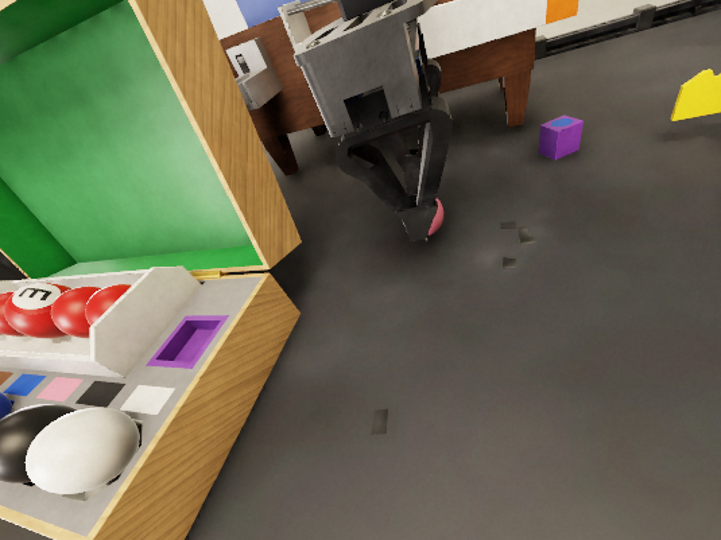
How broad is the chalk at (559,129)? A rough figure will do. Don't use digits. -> three centimetres
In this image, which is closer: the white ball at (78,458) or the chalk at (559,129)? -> the white ball
